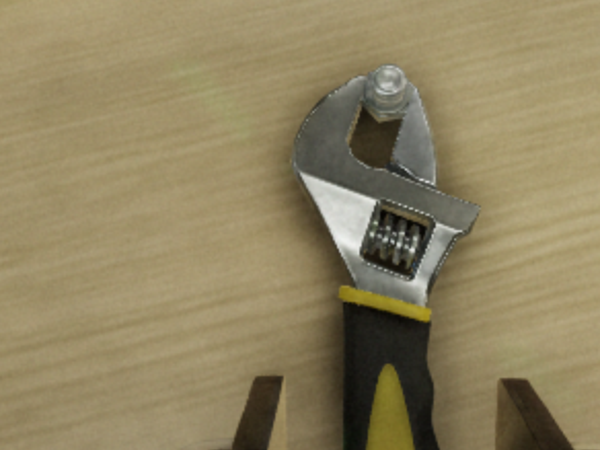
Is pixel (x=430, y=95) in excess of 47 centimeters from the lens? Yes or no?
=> No
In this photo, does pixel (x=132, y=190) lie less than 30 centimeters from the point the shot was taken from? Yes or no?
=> Yes
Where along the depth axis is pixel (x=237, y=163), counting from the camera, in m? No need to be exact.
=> 0.21 meters
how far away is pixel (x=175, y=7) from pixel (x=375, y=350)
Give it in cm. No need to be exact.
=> 12 centimeters
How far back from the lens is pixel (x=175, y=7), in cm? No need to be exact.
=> 21 centimeters
